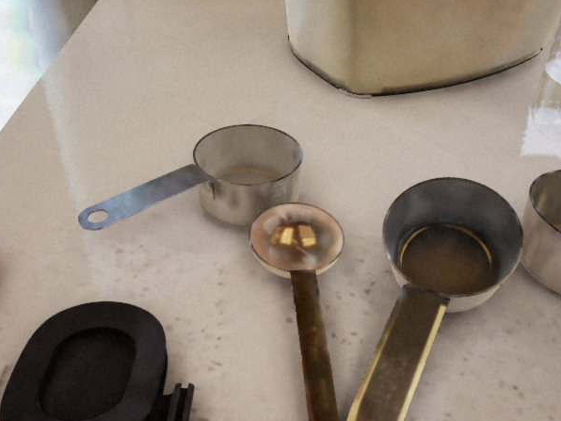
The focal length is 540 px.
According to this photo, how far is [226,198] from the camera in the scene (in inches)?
10.33

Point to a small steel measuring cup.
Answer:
(262,168)

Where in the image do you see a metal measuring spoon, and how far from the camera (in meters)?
(302, 233), 0.265 meters

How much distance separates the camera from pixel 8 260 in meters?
0.253

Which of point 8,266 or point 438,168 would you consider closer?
point 8,266

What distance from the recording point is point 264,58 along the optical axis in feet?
1.435

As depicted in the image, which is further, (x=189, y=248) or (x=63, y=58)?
(x=63, y=58)

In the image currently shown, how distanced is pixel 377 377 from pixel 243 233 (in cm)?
10.6

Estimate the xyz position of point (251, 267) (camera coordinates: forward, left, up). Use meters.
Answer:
(0.256, 0.014, -0.027)

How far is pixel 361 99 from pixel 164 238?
0.631 ft

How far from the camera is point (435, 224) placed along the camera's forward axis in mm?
258

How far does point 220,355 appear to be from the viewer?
0.217m

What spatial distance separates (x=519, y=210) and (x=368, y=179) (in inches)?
3.27

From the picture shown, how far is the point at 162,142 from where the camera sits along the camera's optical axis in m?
0.336

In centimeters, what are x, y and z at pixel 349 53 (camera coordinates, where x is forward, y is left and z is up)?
(36.9, -4.7, 10.7)

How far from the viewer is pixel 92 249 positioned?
0.856 ft

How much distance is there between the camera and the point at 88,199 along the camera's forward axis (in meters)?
0.290

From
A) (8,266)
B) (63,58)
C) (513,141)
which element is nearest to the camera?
(8,266)

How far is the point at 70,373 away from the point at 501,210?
0.183 metres
